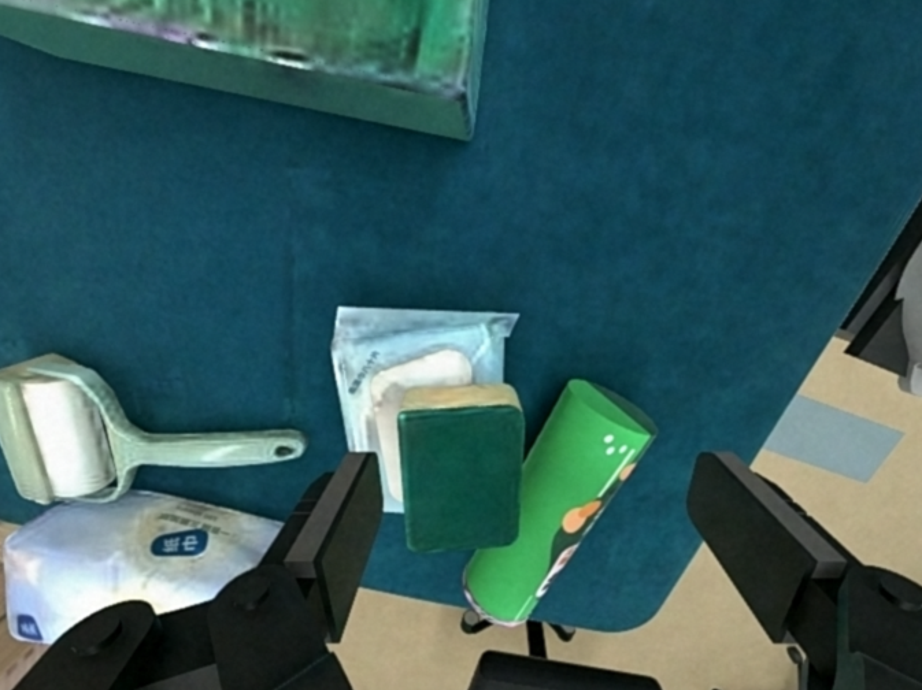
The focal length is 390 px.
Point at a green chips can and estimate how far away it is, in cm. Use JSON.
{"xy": [584, 448], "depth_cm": 25.4}
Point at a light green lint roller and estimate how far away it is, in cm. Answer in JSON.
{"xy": [67, 442], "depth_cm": 28.5}
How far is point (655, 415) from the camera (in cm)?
31.9
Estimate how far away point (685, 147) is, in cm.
24.6
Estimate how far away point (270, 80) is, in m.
0.185
